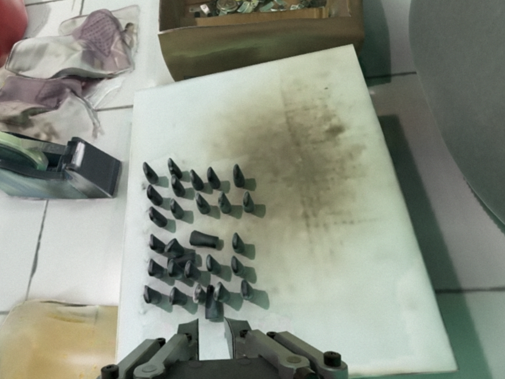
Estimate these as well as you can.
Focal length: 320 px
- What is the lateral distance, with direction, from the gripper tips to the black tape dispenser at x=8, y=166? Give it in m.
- left: 0.249 m
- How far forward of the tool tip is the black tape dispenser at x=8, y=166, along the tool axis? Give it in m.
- 0.185 m
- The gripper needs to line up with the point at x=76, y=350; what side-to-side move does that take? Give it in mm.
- left: 140 mm
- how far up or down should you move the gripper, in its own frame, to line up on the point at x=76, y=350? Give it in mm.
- down: 68 mm
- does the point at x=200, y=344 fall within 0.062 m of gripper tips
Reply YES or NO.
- YES
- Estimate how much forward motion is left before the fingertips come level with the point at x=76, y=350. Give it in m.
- 0.131 m
